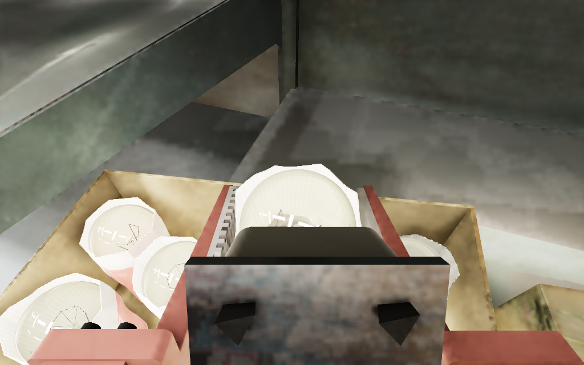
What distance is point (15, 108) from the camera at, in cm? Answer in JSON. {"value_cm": 14.8}
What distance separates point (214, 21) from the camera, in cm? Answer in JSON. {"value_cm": 26.6}
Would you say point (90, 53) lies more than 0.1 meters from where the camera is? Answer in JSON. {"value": true}
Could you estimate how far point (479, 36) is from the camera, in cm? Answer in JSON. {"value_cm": 36.4}
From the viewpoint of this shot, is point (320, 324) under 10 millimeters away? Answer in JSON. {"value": false}
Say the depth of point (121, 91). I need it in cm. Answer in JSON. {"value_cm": 18.9}
